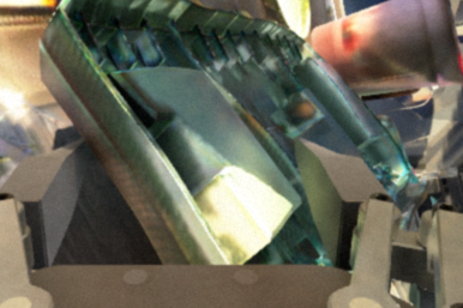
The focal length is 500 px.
Teleop check — nudging the hand 6.8 cm forward, would it still be short of point (x=230, y=46)? True or false?
true
Where does point (x=230, y=46) sit laterally compared with the fingertips? In centimetres, please.
right: 2.3 cm
What's the gripper-frame vertical offset between the gripper's line and point (x=230, y=46)? In centimetres, please.
up: 1.1 cm
